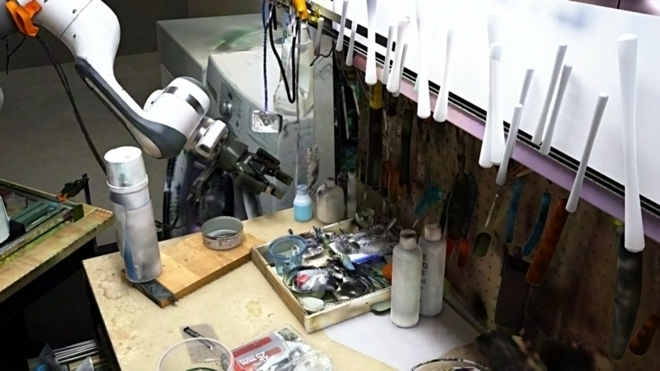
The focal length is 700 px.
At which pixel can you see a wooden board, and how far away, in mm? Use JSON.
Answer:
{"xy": [181, 270], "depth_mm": 1354}

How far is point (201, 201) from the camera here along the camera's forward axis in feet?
7.142

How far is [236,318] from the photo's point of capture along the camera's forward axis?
49.61 inches

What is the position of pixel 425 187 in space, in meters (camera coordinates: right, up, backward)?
(0.185, -0.004, -1.354)

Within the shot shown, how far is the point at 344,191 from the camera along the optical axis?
5.092 ft

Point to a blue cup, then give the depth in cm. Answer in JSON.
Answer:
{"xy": [285, 248], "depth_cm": 138.9}

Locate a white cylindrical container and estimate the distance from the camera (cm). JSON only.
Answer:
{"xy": [126, 209], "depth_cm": 124.3}

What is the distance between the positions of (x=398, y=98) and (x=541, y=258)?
0.445m

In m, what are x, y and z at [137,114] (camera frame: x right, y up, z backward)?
(-0.376, 0.139, -1.356)

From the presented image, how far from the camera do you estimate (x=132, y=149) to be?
4.077 feet

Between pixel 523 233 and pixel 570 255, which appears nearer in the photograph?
pixel 570 255

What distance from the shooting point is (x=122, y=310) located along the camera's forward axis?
127.6cm

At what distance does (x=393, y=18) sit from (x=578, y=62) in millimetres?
288

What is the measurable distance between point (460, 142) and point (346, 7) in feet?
1.222

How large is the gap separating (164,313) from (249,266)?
0.206 meters

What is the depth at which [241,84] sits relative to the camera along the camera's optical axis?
7.120 feet

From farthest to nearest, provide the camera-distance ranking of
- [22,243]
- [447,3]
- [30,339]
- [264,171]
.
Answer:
[30,339]
[22,243]
[264,171]
[447,3]

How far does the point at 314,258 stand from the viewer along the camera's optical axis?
4.647 feet

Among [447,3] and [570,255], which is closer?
[447,3]

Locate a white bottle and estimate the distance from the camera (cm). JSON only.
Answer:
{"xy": [409, 315], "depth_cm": 122.1}

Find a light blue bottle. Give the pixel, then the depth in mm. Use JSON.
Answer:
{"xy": [304, 206], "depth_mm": 1531}

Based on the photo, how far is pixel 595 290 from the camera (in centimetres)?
99.1
